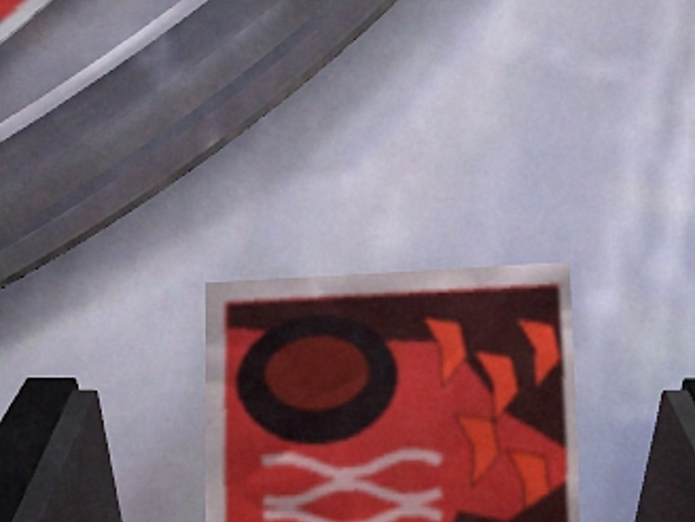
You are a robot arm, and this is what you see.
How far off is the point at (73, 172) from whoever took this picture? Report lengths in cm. I'd estimate 11.1 cm.
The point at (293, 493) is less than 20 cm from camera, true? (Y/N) Y
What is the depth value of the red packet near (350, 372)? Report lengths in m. Around 0.138 m.
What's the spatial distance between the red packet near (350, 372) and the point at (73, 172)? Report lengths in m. ~0.054 m
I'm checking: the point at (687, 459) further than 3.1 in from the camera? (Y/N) Y
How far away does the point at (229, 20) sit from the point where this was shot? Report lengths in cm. About 8.7 cm.
